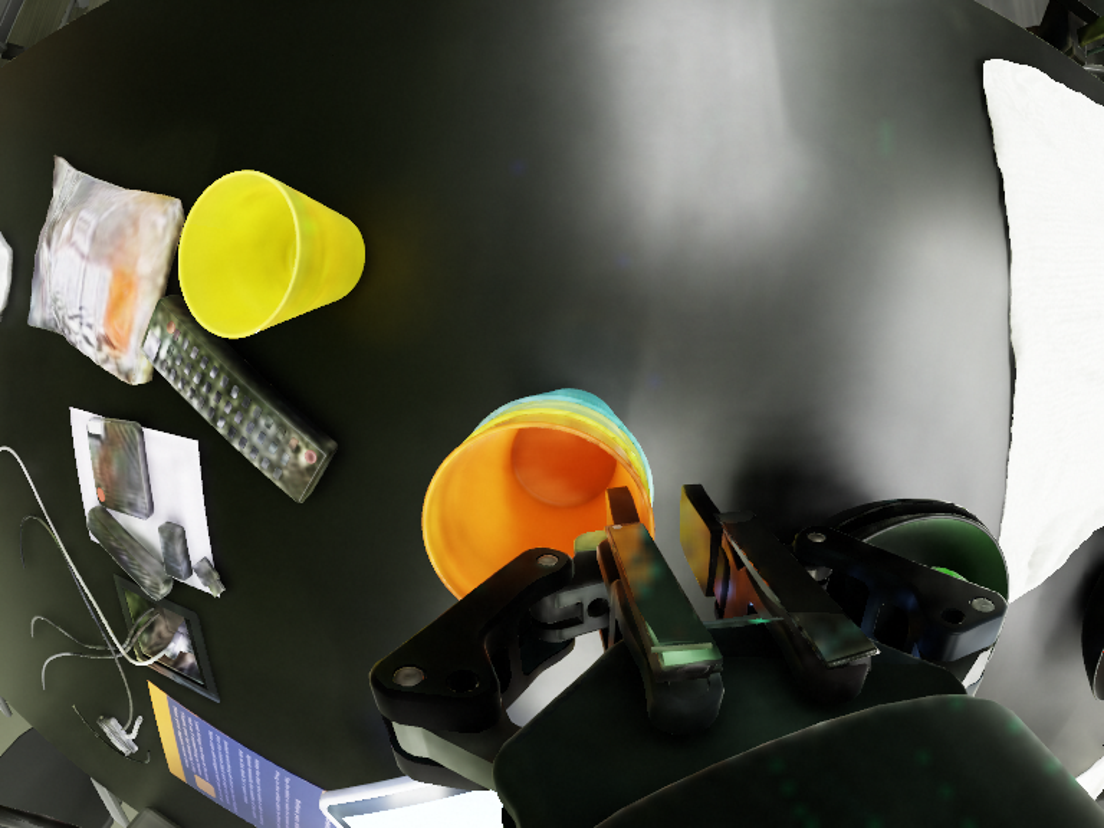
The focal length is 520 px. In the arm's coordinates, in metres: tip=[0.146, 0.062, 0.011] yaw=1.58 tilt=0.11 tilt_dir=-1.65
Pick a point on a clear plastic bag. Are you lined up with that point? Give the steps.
Clear plastic bag: at (130, 263)
Going straight down, the gripper lands at: (651, 501)
Gap right in the image ≈ -0.334 m
Gap up in the image ≈ 0.130 m
Image right, in the arm's axes = (cos(yaw), sin(yaw)) = (cos(1.58), sin(1.58)) = (-0.009, 1.000)
Image up, in the arm's axes = (-sin(yaw), cos(yaw)) = (-1.000, -0.009)
Move = gap right × image right + gap up × image up = -0.334 × (-0.009, 1.000) + 0.130 × (-1.000, -0.009) = (-0.127, -0.335) m
Goal = tip + move = (0.146, 0.062) + (-0.127, -0.335) = (0.019, -0.273) m
Length of the move = √((-0.127)² + (-0.335)²) = 0.358 m
Lined up (within 0.02 m)? 0.358 ≥ 0.02, so no
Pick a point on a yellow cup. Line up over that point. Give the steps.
Yellow cup: at (296, 268)
Going straight down, the gripper lands at: (651, 501)
Gap right in the image ≈ -0.142 m
Gap up in the image ≈ 0.095 m
Image right, in the arm's axes = (cos(yaw), sin(yaw)) = (cos(1.58), sin(1.58)) = (-0.009, 1.000)
Image up, in the arm's axes = (-sin(yaw), cos(yaw)) = (-1.000, -0.009)
Move = gap right × image right + gap up × image up = -0.142 × (-0.009, 1.000) + 0.095 × (-1.000, -0.009) = (-0.094, -0.143) m
Goal = tip + move = (0.146, 0.062) + (-0.094, -0.143) = (0.052, -0.081) m
Length of the move = √((-0.094)² + (-0.143)²) = 0.171 m
Lined up to begin with (within 0.02 m)? 0.171 ≥ 0.02, so no
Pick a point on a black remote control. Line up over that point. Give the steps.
Black remote control: at (262, 411)
Going straight down, the gripper lands at: (651, 501)
Gap right in the image ≈ -0.224 m
Gap up in the image ≈ 0.020 m
Image right, in the arm's axes = (cos(yaw), sin(yaw)) = (cos(1.58), sin(1.58)) = (-0.009, 1.000)
Image up, in the arm's axes = (-sin(yaw), cos(yaw)) = (-1.000, -0.009)
Move = gap right × image right + gap up × image up = -0.224 × (-0.009, 1.000) + 0.020 × (-1.000, -0.009) = (-0.018, -0.224) m
Goal = tip + move = (0.146, 0.062) + (-0.018, -0.224) = (0.128, -0.162) m
Length of the move = √((-0.018)² + (-0.224)²) = 0.225 m
Lined up to begin with (within 0.02 m)? 0.225 ≥ 0.02, so no
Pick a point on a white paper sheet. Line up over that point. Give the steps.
White paper sheet: at (180, 456)
Going straight down, the gripper lands at: (651, 501)
Gap right in the image ≈ -0.330 m
Gap up in the image ≈ -0.015 m (as if seen from straight overhead; perspective puts the point's pixel above the landing spot)
Image right, in the arm's axes = (cos(yaw), sin(yaw)) = (cos(1.58), sin(1.58)) = (-0.009, 1.000)
Image up, in the arm's axes = (-sin(yaw), cos(yaw)) = (-1.000, -0.009)
Move = gap right × image right + gap up × image up = -0.330 × (-0.009, 1.000) + (-0.015) × (-1.000, -0.009) = (0.018, -0.330) m
Goal = tip + move = (0.146, 0.062) + (0.018, -0.330) = (0.164, -0.268) m
Length of the move = √(0.018² + (-0.330)²) = 0.330 m
Lined up to begin with (within 0.02 m)? 0.330 ≥ 0.02, so no
